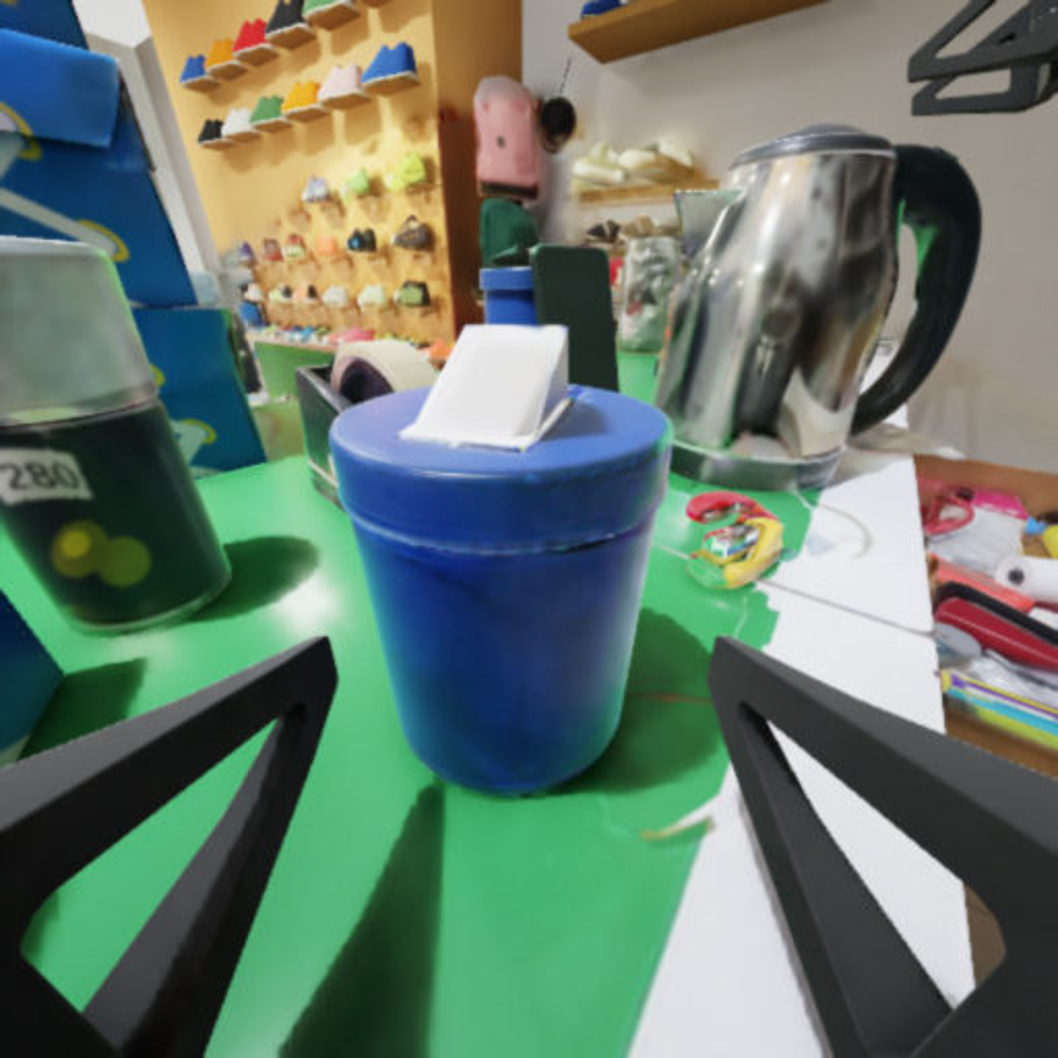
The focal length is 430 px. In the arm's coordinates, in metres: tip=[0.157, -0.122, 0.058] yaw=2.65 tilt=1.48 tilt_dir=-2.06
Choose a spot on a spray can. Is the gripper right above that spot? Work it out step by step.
Spray can: at (139, 561)
Where the gripper would land: (522, 791)
Error right in the picture ≈ -0.160 m
Error up in the picture ≈ 0.073 m
Picture right, in the arm's axes = (cos(yaw), sin(yaw)) = (cos(2.65), sin(2.65)) = (-0.882, 0.472)
Picture up, in the arm's axes = (-sin(yaw), cos(yaw)) = (-0.472, -0.882)
Move = error right · picture right + error up · picture up = -0.160 · (-0.882, 0.472) + 0.073 · (-0.472, -0.882) = (0.107, -0.140) m
New position = tip + move = (0.157, -0.122) + (0.107, -0.140) = (0.264, -0.262) m
Distance to move = √(0.107² + (-0.140)²) = 0.176 m
Lined up (within 0.02 m)? 0.176 ≥ 0.02, so no
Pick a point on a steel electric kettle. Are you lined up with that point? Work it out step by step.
Steel electric kettle: at (798, 226)
Where the gripper would land: (522, 791)
Error right in the picture ≈ 0.161 m
Error up in the picture ≈ 0.237 m
Picture right, in the arm's axes = (cos(yaw), sin(yaw)) = (cos(2.65), sin(2.65)) = (-0.882, 0.472)
Picture up, in the arm's axes = (-sin(yaw), cos(yaw)) = (-0.472, -0.882)
Move = error right · picture right + error up · picture up = 0.161 · (-0.882, 0.472) + 0.237 · (-0.472, -0.882) = (-0.254, -0.133) m
New position = tip + move = (0.157, -0.122) + (-0.254, -0.133) = (-0.097, -0.255) m
Distance to move = √((-0.254)² + (-0.133)²) = 0.287 m
Lined up (within 0.02 m)? 0.287 ≥ 0.02, so no
